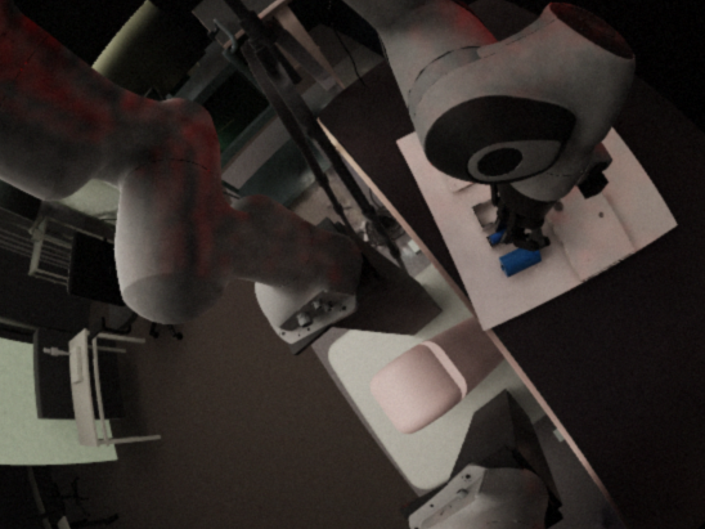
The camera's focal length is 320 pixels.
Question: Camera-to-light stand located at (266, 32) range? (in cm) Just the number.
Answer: 42.0

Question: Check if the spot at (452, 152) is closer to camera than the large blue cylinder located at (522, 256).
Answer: yes

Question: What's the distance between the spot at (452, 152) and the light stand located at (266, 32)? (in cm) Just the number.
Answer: 43.4

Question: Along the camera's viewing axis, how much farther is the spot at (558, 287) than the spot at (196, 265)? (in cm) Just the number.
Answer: 17.7

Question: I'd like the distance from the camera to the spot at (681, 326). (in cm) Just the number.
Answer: 30.3

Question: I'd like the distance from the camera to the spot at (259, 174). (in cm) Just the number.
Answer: 198.3

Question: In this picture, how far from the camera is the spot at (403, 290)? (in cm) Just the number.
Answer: 67.8

